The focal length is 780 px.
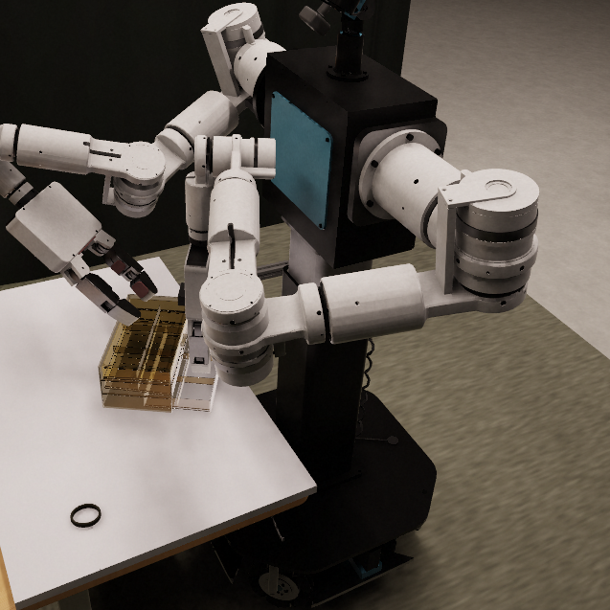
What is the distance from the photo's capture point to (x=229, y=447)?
1.412 m

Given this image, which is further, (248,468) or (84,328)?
(84,328)

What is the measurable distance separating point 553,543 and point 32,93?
1.995m

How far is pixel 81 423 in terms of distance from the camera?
144.0 cm

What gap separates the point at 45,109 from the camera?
247.0cm

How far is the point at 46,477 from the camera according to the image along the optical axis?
4.381 ft

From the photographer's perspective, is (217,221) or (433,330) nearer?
(217,221)

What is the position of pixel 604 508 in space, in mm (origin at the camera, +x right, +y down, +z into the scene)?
(808, 550, 2086)

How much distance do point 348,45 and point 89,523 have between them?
0.866 m

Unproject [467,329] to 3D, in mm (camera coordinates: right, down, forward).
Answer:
(569, 87, 2699)

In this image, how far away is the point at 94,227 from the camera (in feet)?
4.991

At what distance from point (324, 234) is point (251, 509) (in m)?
0.476

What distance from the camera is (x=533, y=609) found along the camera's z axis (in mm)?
1831

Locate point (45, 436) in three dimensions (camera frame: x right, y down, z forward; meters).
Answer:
(-0.464, 0.235, 1.411)

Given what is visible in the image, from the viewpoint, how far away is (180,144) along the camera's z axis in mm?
1507

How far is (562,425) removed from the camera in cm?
233.7

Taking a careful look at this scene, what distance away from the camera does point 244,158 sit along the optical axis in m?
1.220

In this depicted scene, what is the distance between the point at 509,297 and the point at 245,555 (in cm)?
87.0

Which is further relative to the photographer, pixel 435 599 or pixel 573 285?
pixel 573 285

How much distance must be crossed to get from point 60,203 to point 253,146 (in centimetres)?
47.0

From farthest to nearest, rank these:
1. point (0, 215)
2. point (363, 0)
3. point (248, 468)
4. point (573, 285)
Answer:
point (573, 285) > point (0, 215) > point (248, 468) > point (363, 0)

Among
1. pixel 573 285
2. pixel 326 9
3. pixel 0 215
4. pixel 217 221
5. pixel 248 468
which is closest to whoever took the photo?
pixel 217 221

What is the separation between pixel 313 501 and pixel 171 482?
479 millimetres
